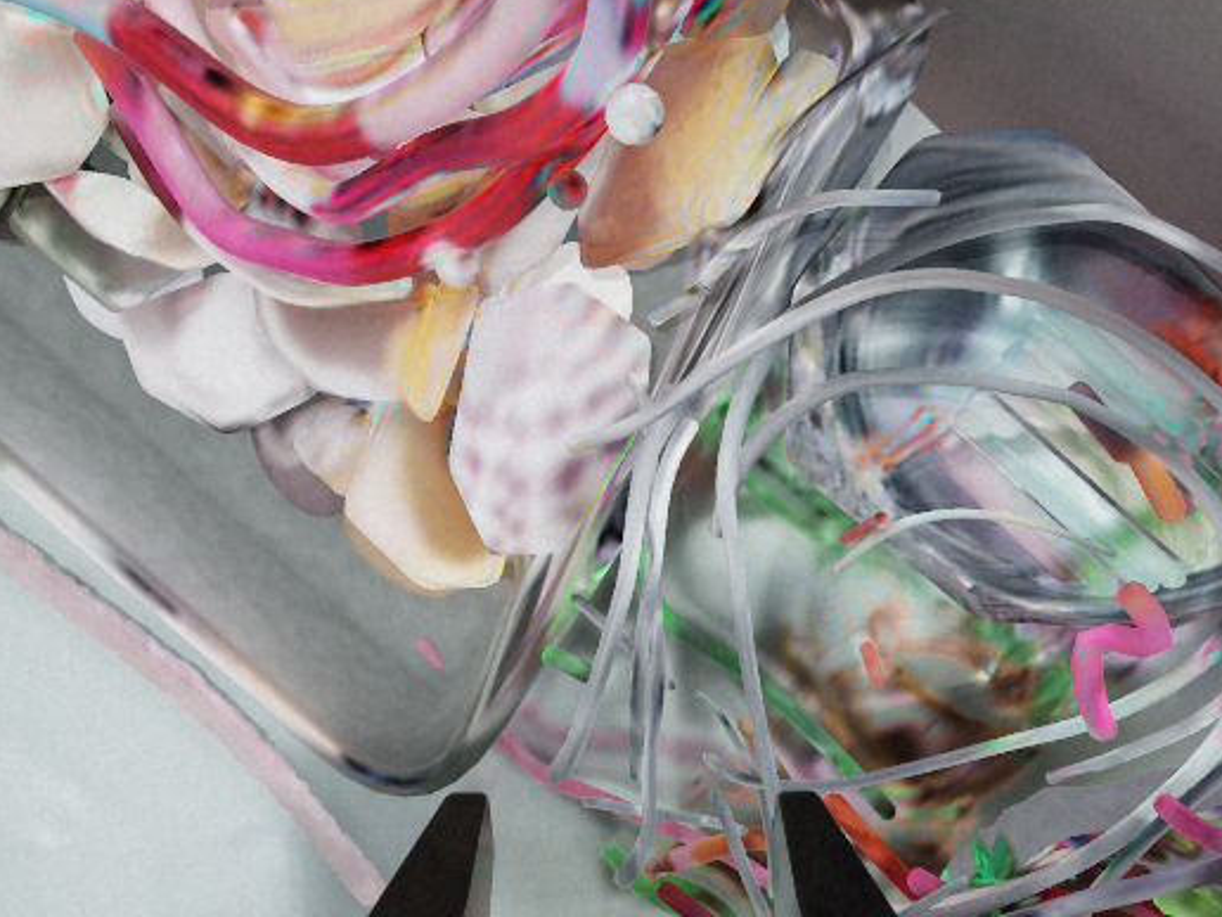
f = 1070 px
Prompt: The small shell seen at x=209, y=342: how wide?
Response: Around 28 mm

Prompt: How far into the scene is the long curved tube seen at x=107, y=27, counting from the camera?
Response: Around 195 mm

